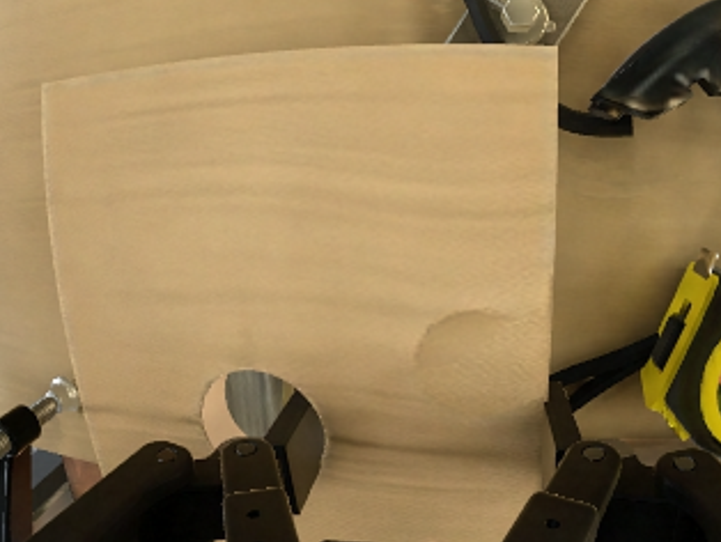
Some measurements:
<question>How far away from the viewer does point <83, 368> sit?</question>
<answer>The distance from the camera to point <83, 368> comes out to 160 mm.</answer>
<question>Estimate the real-world distance between point <83, 368> and point <467, 329>.</question>
<answer>Point <467, 329> lies at a distance from point <83, 368> of about 119 mm.</answer>
<question>What depth does the camera see point <125, 297> at?</question>
<answer>The estimated depth of point <125, 297> from the camera is 150 mm.</answer>
<question>Does the camera see point <471, 531> from a shorter distance than point <598, 469>?</question>
<answer>No</answer>
<question>Which is the far one, point <476, 492> or point <706, 122>?</question>
<answer>Given point <476, 492> and point <706, 122>, the farther one from the lens is point <706, 122>.</answer>
<question>Is point <467, 329> out past 220 mm from the camera?</question>
<answer>No</answer>
